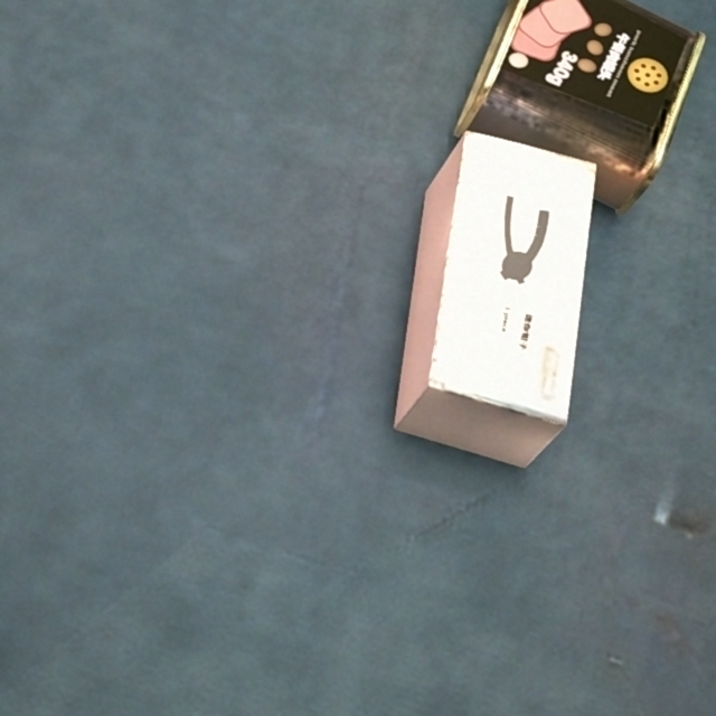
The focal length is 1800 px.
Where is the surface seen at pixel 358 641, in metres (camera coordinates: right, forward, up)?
(0.000, 0.740, -0.116)

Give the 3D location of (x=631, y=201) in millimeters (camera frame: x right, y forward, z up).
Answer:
(127, 838, 73)

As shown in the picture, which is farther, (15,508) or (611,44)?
(611,44)

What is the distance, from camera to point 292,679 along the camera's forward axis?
726 millimetres

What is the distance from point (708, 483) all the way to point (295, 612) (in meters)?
0.205

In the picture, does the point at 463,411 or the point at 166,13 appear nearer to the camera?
the point at 463,411

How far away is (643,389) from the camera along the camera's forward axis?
2.711 feet

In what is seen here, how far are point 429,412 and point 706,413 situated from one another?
0.490 ft

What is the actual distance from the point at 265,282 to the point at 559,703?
22.2 centimetres

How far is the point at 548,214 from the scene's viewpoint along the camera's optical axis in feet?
2.575

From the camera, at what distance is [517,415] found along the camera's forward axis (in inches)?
29.29

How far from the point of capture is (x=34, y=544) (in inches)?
28.36

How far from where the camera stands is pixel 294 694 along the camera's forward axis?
28.49 inches

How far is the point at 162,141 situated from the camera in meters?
0.812

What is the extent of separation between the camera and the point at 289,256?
80.5 centimetres

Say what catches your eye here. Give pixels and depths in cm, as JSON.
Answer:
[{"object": "white box", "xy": [461, 344], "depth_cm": 74.6}]

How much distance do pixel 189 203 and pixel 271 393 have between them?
96 millimetres

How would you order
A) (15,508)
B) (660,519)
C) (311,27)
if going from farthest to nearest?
(311,27)
(660,519)
(15,508)
